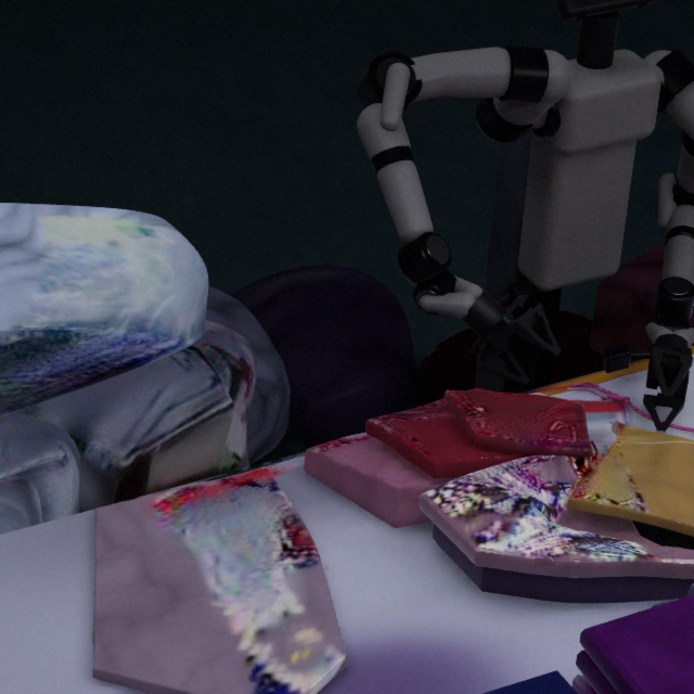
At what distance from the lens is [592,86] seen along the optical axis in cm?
371.5

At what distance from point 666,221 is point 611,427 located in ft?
1.496

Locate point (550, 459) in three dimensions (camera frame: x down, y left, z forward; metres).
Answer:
(0.174, -0.314, 3.547)

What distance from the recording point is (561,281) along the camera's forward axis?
3.939 m

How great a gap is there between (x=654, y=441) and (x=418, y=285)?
1.537 feet

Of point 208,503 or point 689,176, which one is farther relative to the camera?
point 689,176

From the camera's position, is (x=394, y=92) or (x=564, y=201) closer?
(x=394, y=92)

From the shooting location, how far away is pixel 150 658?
3224 mm

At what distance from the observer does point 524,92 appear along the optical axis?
359.8 cm

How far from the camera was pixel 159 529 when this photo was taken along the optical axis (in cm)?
348.2

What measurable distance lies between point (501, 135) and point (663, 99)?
0.949 feet

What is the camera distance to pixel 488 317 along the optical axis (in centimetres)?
346.2

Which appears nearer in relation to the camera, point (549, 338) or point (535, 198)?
point (549, 338)

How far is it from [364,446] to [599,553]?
45.7 cm

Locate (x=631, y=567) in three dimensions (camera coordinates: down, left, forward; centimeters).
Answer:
(32.3, -41.7, 335.8)

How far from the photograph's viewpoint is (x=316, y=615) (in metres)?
3.321

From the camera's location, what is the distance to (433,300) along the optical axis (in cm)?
347.2

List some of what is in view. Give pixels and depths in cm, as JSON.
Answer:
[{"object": "pinkish-red slab", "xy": [528, 419], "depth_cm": 358.1}, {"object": "tan-yellow slab", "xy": [653, 460], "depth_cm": 356.1}]
